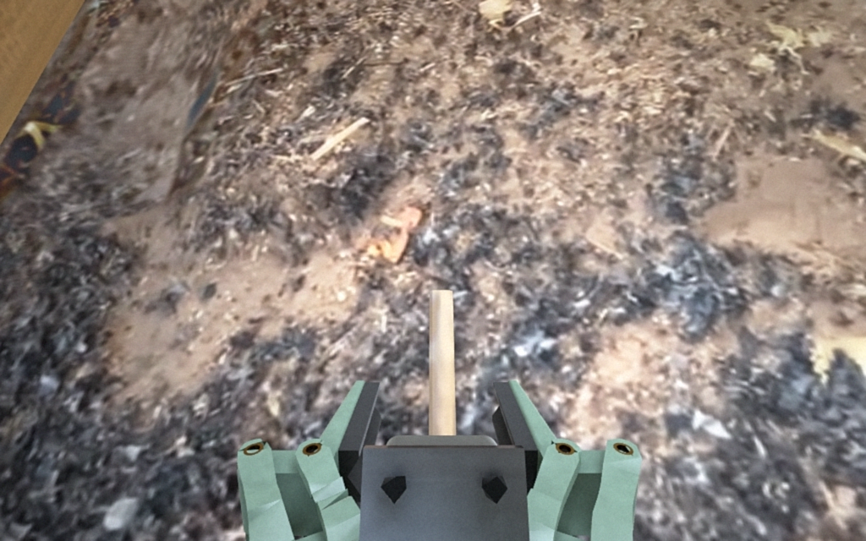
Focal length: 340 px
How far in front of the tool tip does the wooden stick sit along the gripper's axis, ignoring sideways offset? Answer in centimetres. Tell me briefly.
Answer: Something like 3.1 cm.
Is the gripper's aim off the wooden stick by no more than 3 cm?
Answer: Yes.
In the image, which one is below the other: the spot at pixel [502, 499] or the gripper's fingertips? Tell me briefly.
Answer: The spot at pixel [502, 499] appears below the gripper's fingertips in the image.
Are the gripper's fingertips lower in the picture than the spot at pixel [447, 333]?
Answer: Yes.
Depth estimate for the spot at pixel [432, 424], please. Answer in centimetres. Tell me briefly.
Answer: 19.0 cm from the camera.
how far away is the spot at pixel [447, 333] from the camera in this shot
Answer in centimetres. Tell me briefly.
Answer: 20.9 cm, roughly.
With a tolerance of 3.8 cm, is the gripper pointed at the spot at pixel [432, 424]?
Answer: Yes.
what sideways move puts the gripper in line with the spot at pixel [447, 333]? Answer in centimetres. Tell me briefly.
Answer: Looks like 0.7 cm right.
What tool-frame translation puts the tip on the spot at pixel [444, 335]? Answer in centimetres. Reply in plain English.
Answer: 0.5 cm right, 2.0 cm up and 3.5 cm forward in the gripper frame.
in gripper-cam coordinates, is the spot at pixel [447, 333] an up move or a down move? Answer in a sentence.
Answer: Go up.
